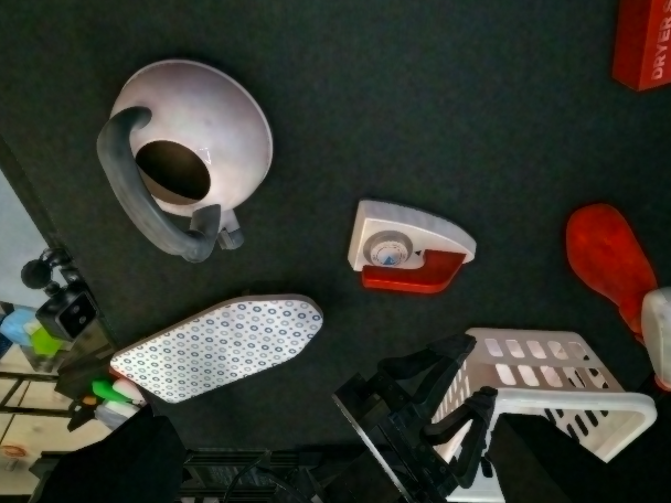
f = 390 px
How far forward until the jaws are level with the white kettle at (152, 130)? 19.9 centimetres
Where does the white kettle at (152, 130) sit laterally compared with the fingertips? left by 12.3 centimetres
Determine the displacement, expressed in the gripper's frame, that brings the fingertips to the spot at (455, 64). right by 8.8 centimetres; up by 8.9 centimetres; forward by 25.3 centimetres
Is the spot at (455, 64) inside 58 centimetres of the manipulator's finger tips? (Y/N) Y
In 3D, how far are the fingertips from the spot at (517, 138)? 31.2 centimetres
